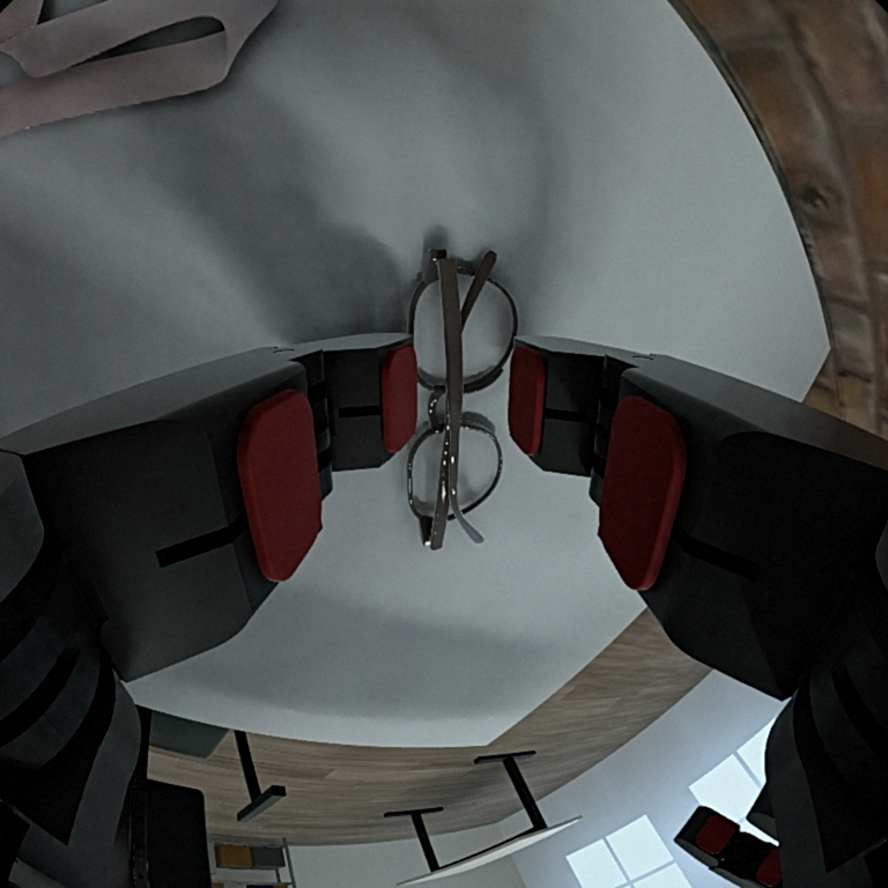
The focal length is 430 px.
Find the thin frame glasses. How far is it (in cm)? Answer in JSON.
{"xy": [444, 474], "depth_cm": 18.3}
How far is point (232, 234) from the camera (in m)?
0.14
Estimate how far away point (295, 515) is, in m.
0.08
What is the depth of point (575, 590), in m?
0.31
